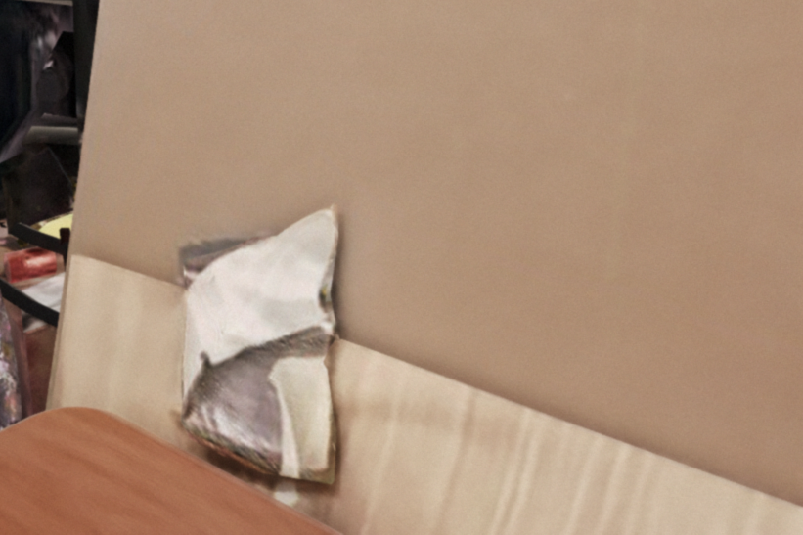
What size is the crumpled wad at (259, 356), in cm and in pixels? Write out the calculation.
True span ≈ 5.2 cm
Edge pixels: (258, 471), (262, 236)
Span in pixels = √((262 - 258)² + (471 - 236)²) = 235 px
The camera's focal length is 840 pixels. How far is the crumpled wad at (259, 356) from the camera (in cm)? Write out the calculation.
Distance = focal length · true span / span in pixels = 840 · 5.2 / 235 = 18.6 cm
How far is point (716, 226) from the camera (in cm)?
13.7
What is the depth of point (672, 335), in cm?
14.2
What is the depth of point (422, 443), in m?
0.168
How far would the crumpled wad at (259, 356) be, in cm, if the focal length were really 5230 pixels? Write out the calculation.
Distance = focal length · true span / span in pixels = 5230 · 5.2 / 235 = 115.7 cm
